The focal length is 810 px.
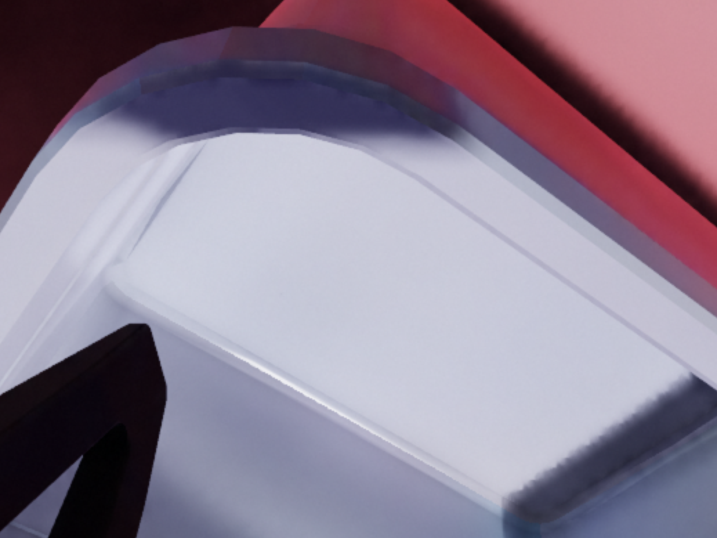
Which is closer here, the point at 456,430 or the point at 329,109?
the point at 329,109

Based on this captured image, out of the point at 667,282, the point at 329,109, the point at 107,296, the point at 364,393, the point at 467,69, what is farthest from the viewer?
the point at 364,393

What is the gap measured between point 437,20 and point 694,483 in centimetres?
40.2

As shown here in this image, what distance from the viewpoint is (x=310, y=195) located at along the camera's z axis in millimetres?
496

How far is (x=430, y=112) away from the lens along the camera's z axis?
0.576ft

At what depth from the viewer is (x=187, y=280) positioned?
544 mm

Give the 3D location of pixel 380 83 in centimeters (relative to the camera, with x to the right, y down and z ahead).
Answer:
(0.5, -4.0, 17.3)

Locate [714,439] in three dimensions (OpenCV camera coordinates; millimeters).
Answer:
(260, 124, 575)

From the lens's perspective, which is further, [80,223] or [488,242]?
[488,242]

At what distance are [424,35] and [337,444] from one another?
1.172 ft

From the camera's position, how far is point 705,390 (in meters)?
0.567

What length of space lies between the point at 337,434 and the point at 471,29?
320 mm

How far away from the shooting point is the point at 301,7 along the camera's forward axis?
0.947 ft

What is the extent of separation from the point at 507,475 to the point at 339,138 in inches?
20.31

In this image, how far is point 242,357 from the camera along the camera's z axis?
57.8 cm

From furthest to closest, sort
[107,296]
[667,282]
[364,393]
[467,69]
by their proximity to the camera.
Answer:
1. [364,393]
2. [107,296]
3. [467,69]
4. [667,282]

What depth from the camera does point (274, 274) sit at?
0.535 m

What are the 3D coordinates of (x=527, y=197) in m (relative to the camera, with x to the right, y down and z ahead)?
(0.039, -0.017, 0.184)

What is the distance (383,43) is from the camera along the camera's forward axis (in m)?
0.253

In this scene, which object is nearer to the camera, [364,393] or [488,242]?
[488,242]

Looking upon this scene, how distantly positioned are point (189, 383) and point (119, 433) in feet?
1.458

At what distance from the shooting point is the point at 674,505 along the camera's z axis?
1.892 ft

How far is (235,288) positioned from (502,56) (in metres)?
0.241
